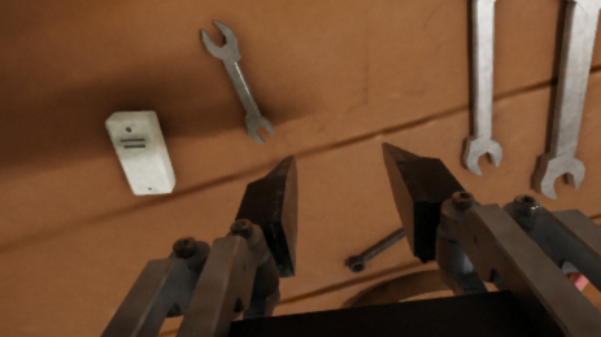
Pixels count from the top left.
Operator: I need to know which is nearer the camera, the small spanner at (225, 52) or the grey spanner at (567, 114).
Robot: the small spanner
Operator: What is the depth value of the small rectangular box?
Robot: approx. 181 mm
Operator: What's the camera's distance to the bright medium spanner at (483, 66)?
Robot: approx. 177 mm
